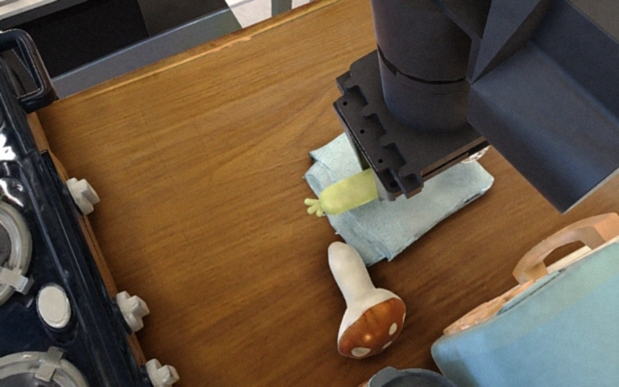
Operator: distance camera the spot at 492,80
(in m) Format: JSON
Robot: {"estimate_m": 0.16}
Operator: distance camera the mushroom @ 371,330
(in m) Format: JSON
Robot: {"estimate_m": 0.31}
Operator: distance camera the spot at 223,260
(in m) Format: JSON
Robot: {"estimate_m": 0.37}
Operator: distance camera the spot at 289,293
(in m) Format: JSON
Robot: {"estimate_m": 0.36}
Operator: distance camera the spot at 464,92
(in m) Format: JSON
Robot: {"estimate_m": 0.22}
Operator: distance camera the spot at 189,350
(in m) Format: JSON
Robot: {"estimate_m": 0.34}
Operator: the depth at the spot at 556,13 (m)? Format: JSON
Robot: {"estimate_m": 0.14}
Operator: the depth at the spot at 568,1 (m)? Format: JSON
Robot: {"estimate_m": 0.13}
